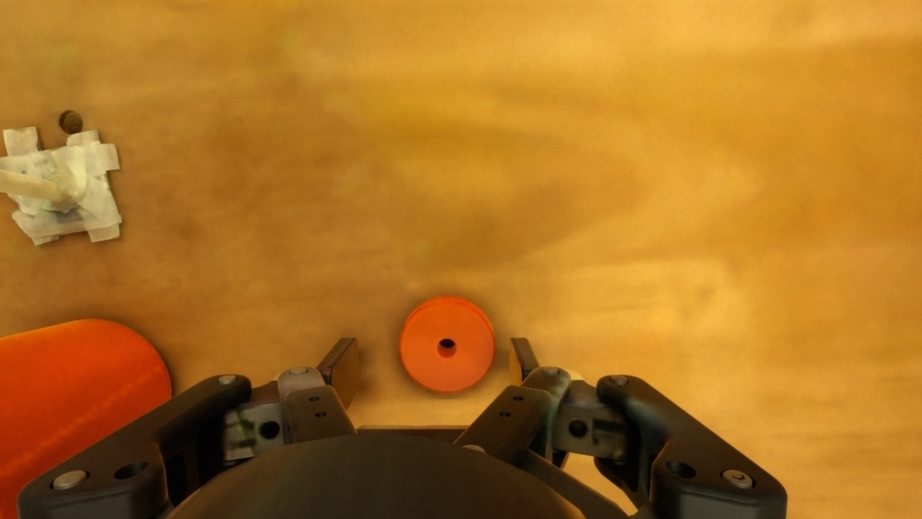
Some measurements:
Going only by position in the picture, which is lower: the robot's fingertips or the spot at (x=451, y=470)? The spot at (x=451, y=470) is lower in the picture.
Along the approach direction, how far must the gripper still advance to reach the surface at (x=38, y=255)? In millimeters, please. The surface at (x=38, y=255) is 5 mm ahead.
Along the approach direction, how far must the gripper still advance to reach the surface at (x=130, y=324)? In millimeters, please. The surface at (x=130, y=324) is 5 mm ahead.
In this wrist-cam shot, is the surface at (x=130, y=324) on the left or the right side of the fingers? Should be left.
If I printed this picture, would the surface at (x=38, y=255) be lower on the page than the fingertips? No.
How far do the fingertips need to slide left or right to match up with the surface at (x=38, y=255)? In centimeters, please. Close to 15.7 cm left.
